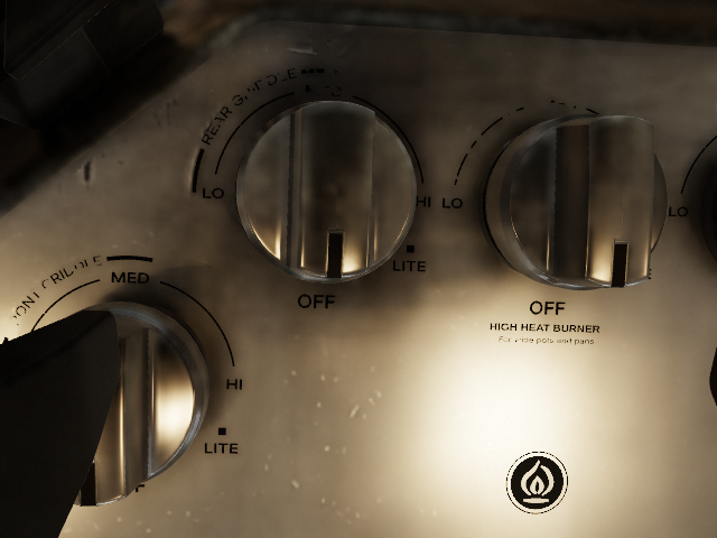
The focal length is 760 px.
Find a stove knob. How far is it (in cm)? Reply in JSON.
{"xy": [595, 193], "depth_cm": 16.3}
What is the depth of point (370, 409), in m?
0.202
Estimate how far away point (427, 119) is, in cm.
19.8
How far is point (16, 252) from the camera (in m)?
0.191
